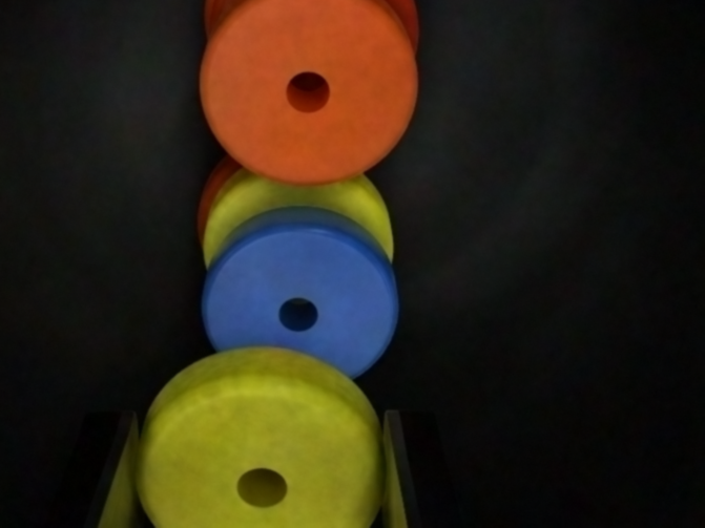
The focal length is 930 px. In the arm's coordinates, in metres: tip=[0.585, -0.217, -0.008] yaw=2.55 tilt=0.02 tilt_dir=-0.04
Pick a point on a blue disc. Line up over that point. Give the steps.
Blue disc: at (352, 303)
Where the gripper would land: (273, 321)
Gap right in the image ≈ 0.015 m
Gap up in the image ≈ 0.004 m
Image right, in the arm's axes = (cos(yaw), sin(yaw)) = (cos(2.55), sin(2.55)) = (-0.830, 0.558)
Image up, in the arm's axes = (-sin(yaw), cos(yaw)) = (-0.558, -0.830)
Move = gap right · image right + gap up · image up = 0.015 · (-0.830, 0.558) + 0.004 · (-0.558, -0.830) = (-0.015, 0.005) m
Goal = tip + move = (0.585, -0.217) + (-0.015, 0.005) = (0.570, -0.212) m
Distance to move = √((-0.015)² + 0.005²) = 0.016 m
Lined up already (within 0.02 m)? 0.016 < 0.02, so yes
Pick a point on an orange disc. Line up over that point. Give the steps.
Orange disc: at (249, 94)
Where the gripper would land: (273, 321)
Gap right in the image ≈ -0.003 m
Gap up in the image ≈ 0.045 m
Image right, in the arm's axes = (cos(yaw), sin(yaw)) = (cos(2.55), sin(2.55)) = (-0.830, 0.558)
Image up, in the arm's axes = (-sin(yaw), cos(yaw)) = (-0.558, -0.830)
Move = gap right · image right + gap up · image up = -0.003 · (-0.830, 0.558) + 0.045 · (-0.558, -0.830) = (-0.023, -0.039) m
Goal = tip + move = (0.585, -0.217) + (-0.023, -0.039) = (0.562, -0.256) m
Distance to move = √((-0.023)² + (-0.039)²) = 0.045 m
Lined up already (within 0.02 m)? 0.045 ≥ 0.02, so no
